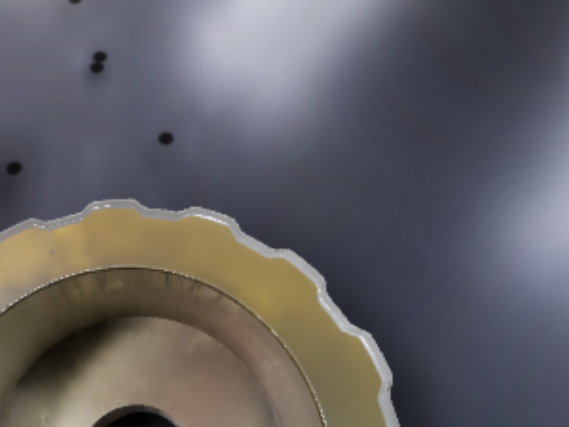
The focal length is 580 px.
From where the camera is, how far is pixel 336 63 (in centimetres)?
11.3

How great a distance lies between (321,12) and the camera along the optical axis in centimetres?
11.8

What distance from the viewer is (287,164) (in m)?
0.103

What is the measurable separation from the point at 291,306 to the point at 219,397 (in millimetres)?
21

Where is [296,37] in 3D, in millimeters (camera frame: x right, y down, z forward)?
(2, -35, 115)

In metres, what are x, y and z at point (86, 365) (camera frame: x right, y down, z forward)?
(-0.026, 0.020, 0.073)

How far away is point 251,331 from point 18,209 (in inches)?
1.99

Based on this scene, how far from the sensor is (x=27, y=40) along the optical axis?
4.12 inches

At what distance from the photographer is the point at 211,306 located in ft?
0.219

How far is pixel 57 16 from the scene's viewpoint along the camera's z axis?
0.108 meters

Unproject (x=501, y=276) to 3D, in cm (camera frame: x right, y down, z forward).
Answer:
(3.4, 1.0, 10.1)

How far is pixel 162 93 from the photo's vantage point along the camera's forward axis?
0.344ft

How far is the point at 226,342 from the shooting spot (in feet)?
0.248

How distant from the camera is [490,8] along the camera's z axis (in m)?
0.125
